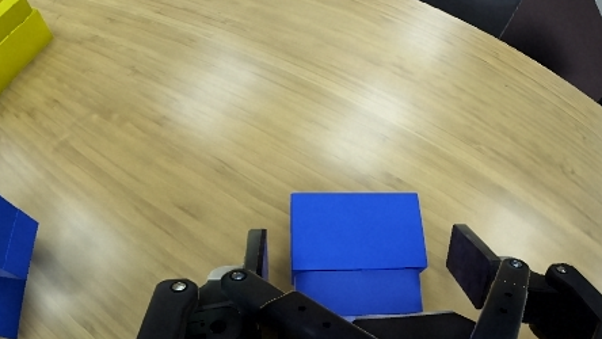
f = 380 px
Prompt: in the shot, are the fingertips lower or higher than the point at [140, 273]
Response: In the shot, the fingertips appear higher than the point at [140, 273].

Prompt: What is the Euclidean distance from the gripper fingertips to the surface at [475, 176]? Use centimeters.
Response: Close to 10.4 cm.

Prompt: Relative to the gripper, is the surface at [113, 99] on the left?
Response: Yes

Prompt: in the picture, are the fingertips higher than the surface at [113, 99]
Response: No.

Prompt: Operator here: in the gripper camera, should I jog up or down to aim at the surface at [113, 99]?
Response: Head up to aim at the surface at [113, 99].

